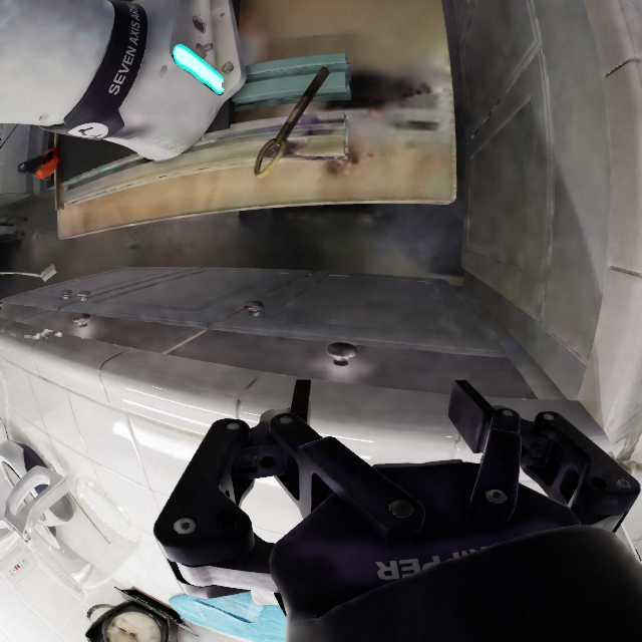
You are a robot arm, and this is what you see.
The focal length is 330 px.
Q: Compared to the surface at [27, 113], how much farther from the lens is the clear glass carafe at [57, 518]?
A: Estimated 4.8 inches.
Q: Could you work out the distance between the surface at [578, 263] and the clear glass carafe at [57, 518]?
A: ~24.9 inches
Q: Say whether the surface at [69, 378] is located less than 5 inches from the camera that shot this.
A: no
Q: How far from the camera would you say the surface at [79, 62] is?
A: 4.9 inches.
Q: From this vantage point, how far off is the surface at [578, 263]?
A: 9.9 inches.
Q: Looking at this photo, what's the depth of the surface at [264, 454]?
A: Close to 4.2 inches.
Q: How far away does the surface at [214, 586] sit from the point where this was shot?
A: Looks like 2.4 inches.
